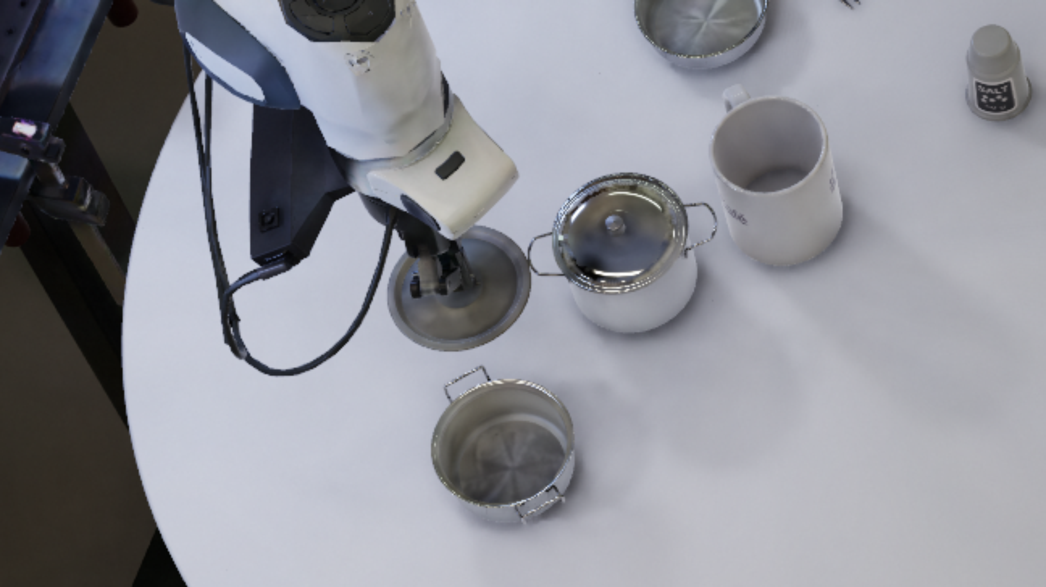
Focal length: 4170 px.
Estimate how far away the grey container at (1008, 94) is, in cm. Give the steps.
Physical size ≈ 4.1 cm
Edges: (967, 72), (1025, 72)
Apparent size = 1025 - 967 = 58 px
Distance from the camera = focal length × physical size / apparent size = 4170 × 4.1 / 58 = 294.8 cm
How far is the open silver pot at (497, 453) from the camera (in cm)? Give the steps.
Physical size ≈ 10.1 cm
Edges: (487, 520), (518, 379)
Apparent size = √((518 - 487)² + (520 - 379)²) = 144 px
Distance from the camera = focal length × physical size / apparent size = 4170 × 10.1 / 144 = 292.5 cm
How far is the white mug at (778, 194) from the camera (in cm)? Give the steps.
Physical size ≈ 12.3 cm
Edges: (758, 97), (793, 264)
Apparent size = √((793 - 758)² + (264 - 97)²) = 171 px
Distance from the camera = focal length × physical size / apparent size = 4170 × 12.3 / 171 = 299.9 cm
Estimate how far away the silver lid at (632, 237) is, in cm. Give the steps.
Physical size ≈ 9.4 cm
Edges: (552, 237), (686, 237)
Apparent size = 686 - 552 = 134 px
Distance from the camera = focal length × physical size / apparent size = 4170 × 9.4 / 134 = 292.5 cm
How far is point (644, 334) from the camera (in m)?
2.93
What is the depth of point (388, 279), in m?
2.99
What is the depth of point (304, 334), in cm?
298.3
